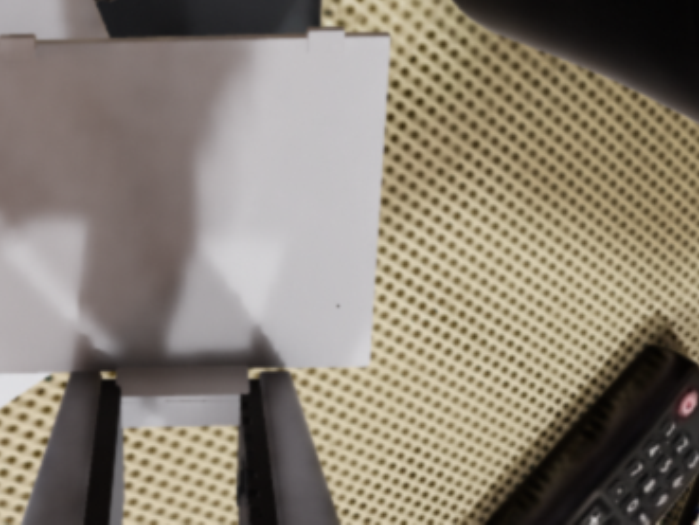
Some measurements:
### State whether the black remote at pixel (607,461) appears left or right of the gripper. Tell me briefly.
Relative to the end effector, the black remote at pixel (607,461) falls on the right.

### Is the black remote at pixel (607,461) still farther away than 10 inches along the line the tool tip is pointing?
no

